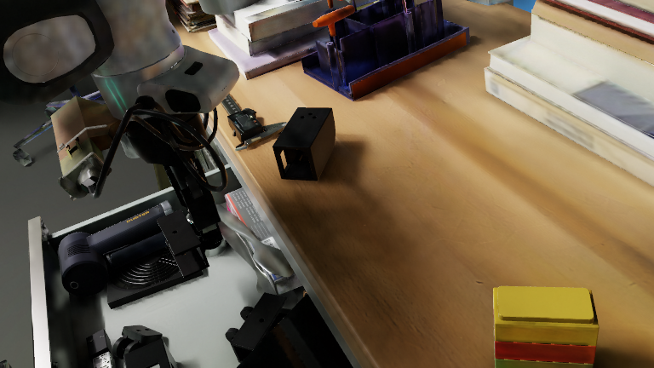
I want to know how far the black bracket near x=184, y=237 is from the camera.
Looks like 653 millimeters.
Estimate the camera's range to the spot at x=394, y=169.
About 643 millimeters.
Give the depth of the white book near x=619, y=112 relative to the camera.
554 millimeters, roughly.
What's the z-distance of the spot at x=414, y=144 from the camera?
Depth: 673 millimeters.
